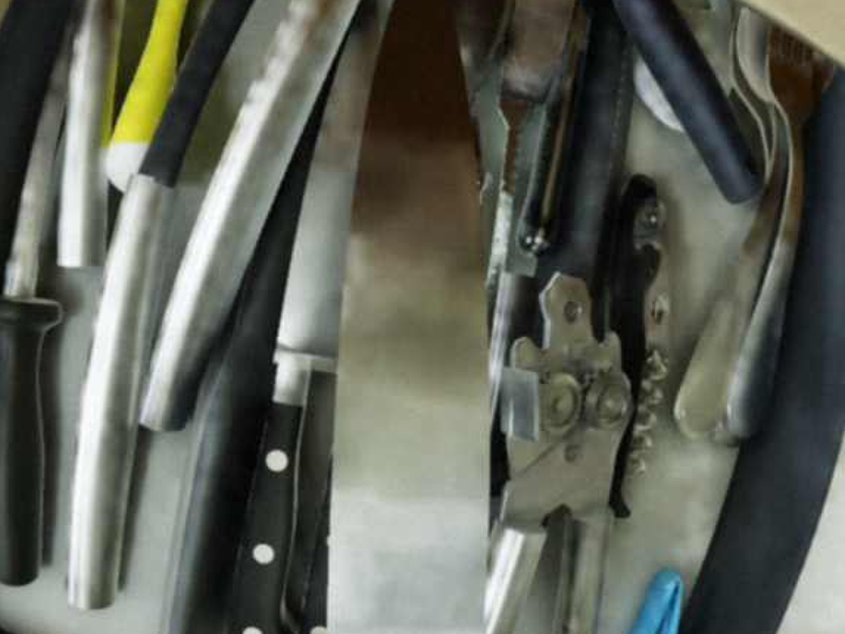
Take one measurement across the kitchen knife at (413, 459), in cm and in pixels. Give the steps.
Real size ~ 3.6 cm
Edge pixels: (332, 455), (490, 463)
Size in pixels = sqrt((490 - 332)**2 + (463 - 455)**2) = 158 px
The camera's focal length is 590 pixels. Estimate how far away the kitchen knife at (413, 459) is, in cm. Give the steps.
Distance from the camera = focal length * real size / size in pixels = 590 * 3.6 / 158 = 13.4 cm
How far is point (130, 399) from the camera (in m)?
0.185
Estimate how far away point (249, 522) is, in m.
0.193
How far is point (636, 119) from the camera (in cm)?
19.7
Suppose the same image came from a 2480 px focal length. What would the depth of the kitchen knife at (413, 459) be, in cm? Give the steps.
Distance from the camera = focal length * real size / size in pixels = 2480 * 3.6 / 158 = 56.5 cm
